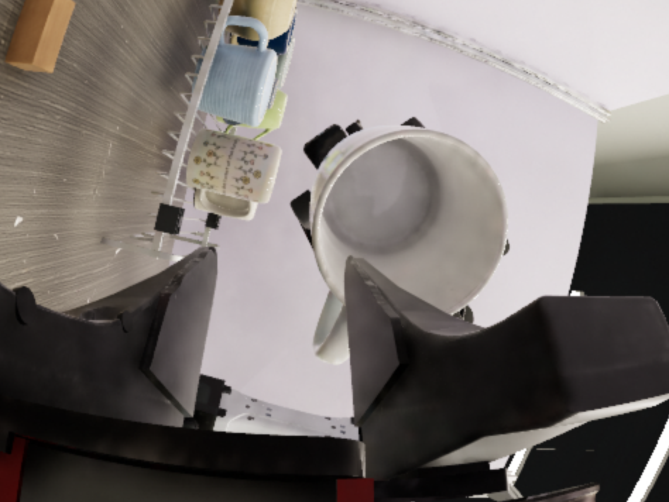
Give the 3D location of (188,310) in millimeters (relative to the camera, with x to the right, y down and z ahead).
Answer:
(-40, 17, 107)

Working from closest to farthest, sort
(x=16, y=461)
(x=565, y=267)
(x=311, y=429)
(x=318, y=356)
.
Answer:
(x=16, y=461) → (x=318, y=356) → (x=311, y=429) → (x=565, y=267)

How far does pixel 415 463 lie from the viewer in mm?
72

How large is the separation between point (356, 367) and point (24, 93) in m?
0.264

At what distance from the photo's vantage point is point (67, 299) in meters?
0.342

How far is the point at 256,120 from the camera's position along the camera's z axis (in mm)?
472

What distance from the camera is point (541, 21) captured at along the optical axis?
2.124ft

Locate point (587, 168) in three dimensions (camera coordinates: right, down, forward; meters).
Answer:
(0.673, -0.215, 0.930)

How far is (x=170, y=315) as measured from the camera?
3.54 inches

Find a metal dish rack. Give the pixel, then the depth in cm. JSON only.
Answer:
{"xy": [168, 226], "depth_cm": 40.8}

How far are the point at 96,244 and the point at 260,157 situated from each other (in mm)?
243

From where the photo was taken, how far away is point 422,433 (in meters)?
0.070

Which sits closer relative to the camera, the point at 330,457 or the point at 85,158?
the point at 330,457

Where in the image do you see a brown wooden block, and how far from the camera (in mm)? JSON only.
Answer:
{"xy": [35, 16], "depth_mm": 168}

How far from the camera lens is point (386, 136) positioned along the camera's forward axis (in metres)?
0.156

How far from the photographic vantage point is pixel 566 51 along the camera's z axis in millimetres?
712

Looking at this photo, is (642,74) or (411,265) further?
(642,74)

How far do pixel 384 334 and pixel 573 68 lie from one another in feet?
3.165

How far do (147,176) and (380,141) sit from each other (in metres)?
0.439

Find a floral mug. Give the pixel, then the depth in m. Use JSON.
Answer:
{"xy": [213, 172], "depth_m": 0.527}
